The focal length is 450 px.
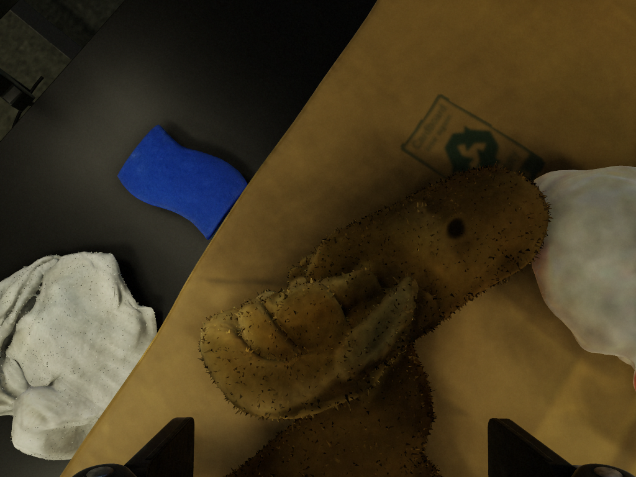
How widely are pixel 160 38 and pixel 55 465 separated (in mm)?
435

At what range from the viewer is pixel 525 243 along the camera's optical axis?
0.451 ft

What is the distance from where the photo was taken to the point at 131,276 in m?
0.443

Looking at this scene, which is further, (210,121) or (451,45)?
(210,121)

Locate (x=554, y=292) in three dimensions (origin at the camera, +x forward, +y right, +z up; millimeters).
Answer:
(145, 77, -18)

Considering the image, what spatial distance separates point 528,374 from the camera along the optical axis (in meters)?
0.176

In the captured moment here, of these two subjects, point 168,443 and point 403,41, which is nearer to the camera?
point 168,443

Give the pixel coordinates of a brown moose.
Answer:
[259, 358]

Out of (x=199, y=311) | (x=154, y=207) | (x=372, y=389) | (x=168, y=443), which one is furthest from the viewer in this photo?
(x=154, y=207)

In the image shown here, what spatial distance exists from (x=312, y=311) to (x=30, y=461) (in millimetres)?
452

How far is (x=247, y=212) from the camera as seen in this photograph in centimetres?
17.5

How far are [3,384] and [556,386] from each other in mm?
439

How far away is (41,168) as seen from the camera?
455 millimetres

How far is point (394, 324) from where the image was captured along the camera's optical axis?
0.113 metres

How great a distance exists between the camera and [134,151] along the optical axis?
1.426ft

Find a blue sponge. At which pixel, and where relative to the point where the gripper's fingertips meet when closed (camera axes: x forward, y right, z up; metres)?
(168,177), offset (0.281, -0.150, 0.122)

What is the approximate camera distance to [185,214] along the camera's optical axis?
1.399 ft

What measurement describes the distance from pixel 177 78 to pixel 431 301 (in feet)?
1.376

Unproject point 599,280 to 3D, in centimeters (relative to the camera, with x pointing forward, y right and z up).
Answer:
(13.4, 8.4, -1.3)
